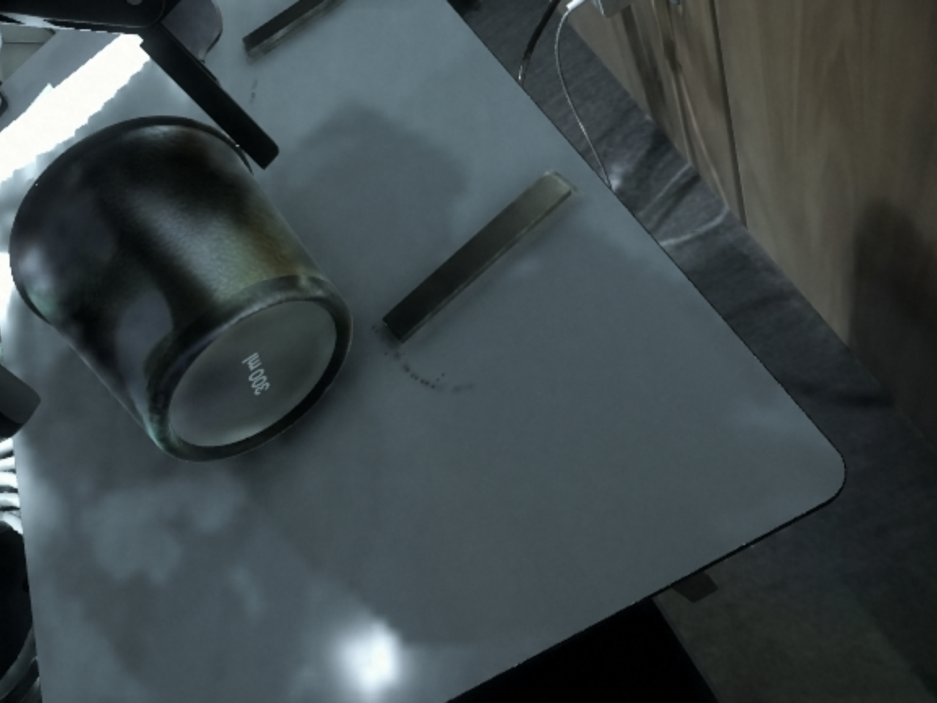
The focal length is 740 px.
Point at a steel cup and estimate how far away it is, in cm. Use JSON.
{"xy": [189, 248], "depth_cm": 16.2}
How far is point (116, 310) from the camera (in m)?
0.162
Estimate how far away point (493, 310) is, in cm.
18.8
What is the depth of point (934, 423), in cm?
74.1
